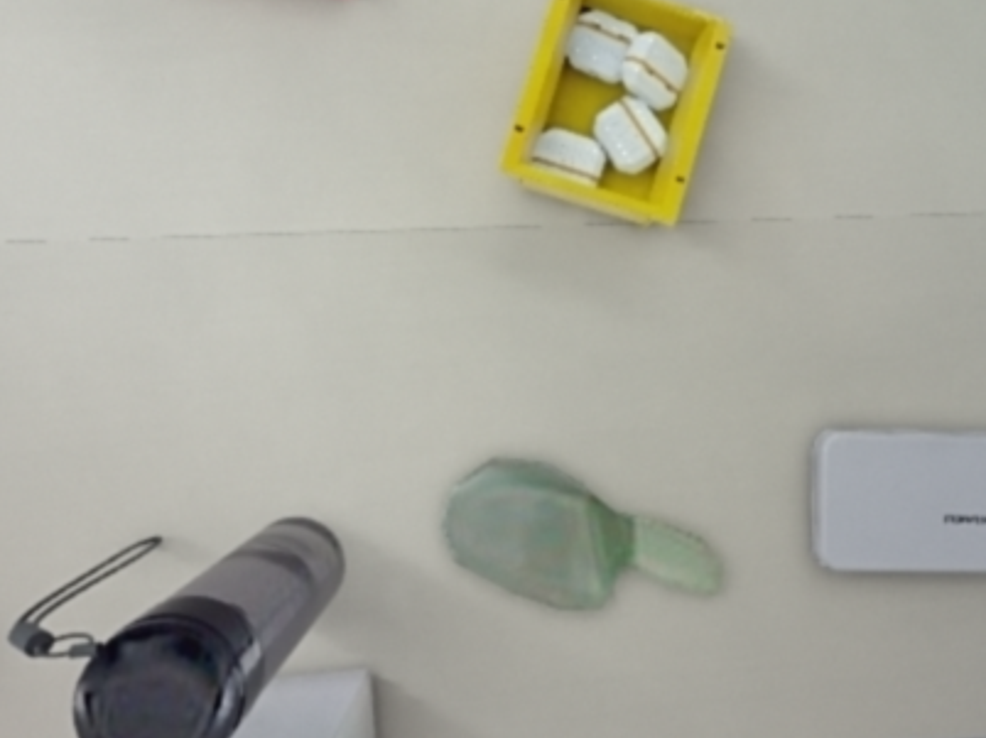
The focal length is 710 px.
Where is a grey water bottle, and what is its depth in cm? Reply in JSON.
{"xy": [310, 574], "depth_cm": 44.0}
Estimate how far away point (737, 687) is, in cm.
52.6
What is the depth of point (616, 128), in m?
0.517
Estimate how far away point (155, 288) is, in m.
0.515
